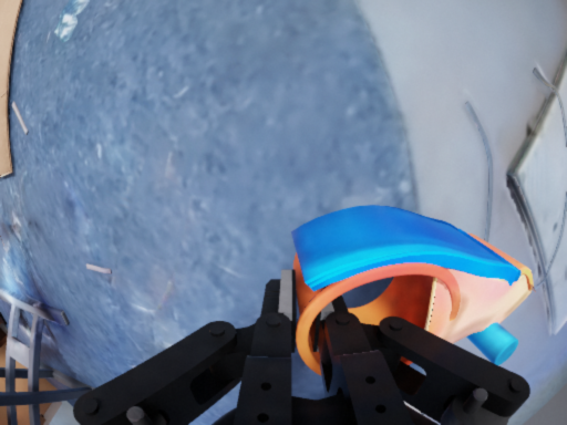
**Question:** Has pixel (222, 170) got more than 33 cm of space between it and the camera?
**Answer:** no

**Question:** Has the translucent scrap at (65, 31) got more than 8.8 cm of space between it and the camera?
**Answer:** yes

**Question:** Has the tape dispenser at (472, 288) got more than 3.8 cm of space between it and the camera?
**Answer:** yes

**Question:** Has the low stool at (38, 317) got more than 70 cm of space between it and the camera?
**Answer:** no

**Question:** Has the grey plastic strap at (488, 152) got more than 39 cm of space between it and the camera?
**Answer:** no

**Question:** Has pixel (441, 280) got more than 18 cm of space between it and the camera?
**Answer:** no

